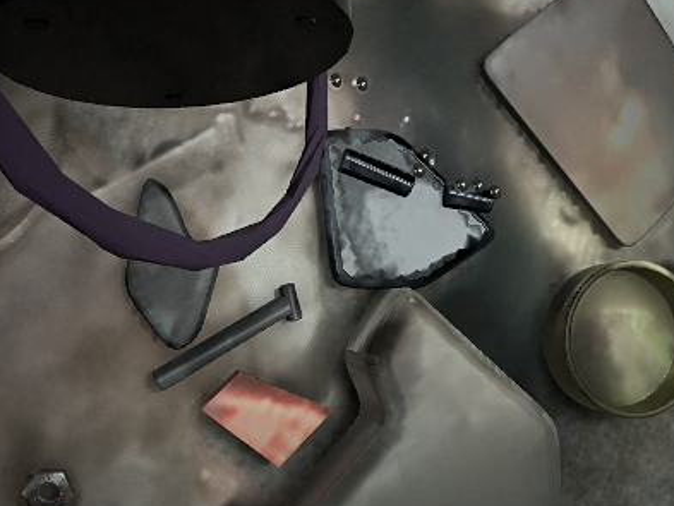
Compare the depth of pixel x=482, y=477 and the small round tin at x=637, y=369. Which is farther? the small round tin at x=637, y=369
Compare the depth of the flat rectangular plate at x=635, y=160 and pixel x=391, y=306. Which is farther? the flat rectangular plate at x=635, y=160
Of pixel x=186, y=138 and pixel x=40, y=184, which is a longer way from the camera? pixel x=186, y=138
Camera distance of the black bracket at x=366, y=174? 33.9cm
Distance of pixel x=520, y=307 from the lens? 36.6cm
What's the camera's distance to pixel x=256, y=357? 34.3cm
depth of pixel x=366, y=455 30.7cm
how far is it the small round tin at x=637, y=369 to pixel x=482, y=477 9.6cm
